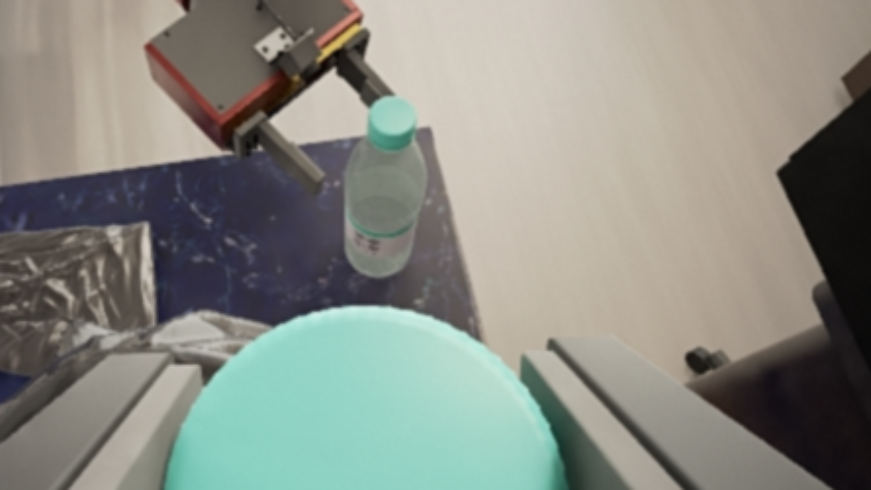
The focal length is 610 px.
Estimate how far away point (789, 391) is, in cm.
32.1
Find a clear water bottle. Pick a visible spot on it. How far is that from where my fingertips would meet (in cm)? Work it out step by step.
Where the fingertips would meet: at (364, 472), depth ≈ 6.5 cm
Clear water bottle: at (390, 214), depth ≈ 46.3 cm
Forward = object depth - fingertip depth = 46.3 - 6.5 = 39.8 cm
Right of the fingertips ≈ 2.9 cm
Down from the fingertips ≈ -9.9 cm
Straight-line distance = sqrt(forward^2 + right^2 + down^2) = sqrt(39.8^2 + 2.9^2 + (-9.9)^2) = 41.1 cm
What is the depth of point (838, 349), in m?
0.272
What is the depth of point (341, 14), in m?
0.471
